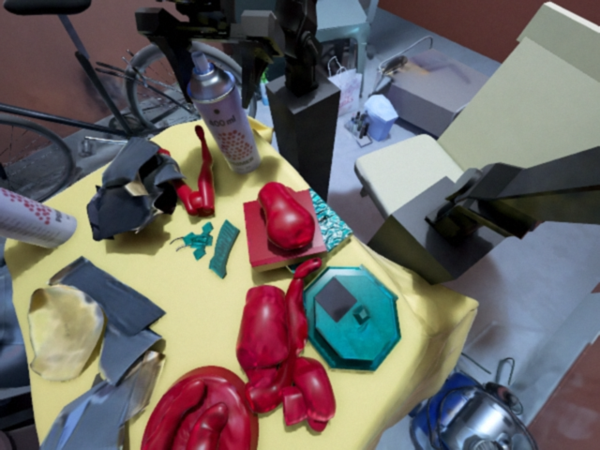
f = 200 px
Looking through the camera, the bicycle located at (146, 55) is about 0.83 metres away.
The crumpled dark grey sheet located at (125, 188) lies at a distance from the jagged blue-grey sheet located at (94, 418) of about 0.32 metres.
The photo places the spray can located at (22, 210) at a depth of 0.32 metres.
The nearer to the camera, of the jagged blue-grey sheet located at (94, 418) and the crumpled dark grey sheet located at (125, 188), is the jagged blue-grey sheet.
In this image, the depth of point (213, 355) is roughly 0.29 metres.
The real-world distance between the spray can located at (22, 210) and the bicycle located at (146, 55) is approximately 0.87 metres.
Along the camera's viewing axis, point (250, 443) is 0.24 metres out.
